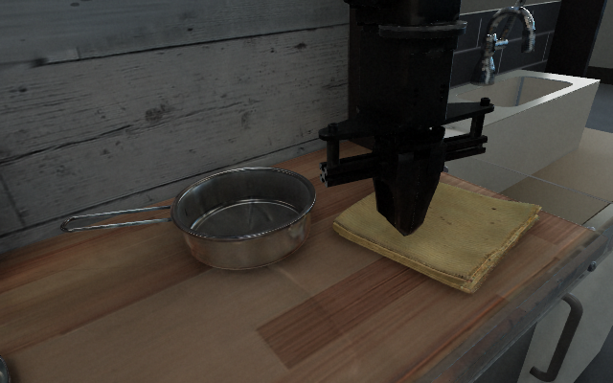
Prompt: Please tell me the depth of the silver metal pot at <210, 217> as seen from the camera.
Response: The camera is 0.289 meters from the silver metal pot at <210, 217>.

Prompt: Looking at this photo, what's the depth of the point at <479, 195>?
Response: 0.287 meters, roughly.

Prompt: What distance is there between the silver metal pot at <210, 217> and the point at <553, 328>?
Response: Roughly 0.392 meters.

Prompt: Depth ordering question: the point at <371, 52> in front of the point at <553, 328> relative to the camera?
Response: yes

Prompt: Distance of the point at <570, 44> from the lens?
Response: 0.608 meters.

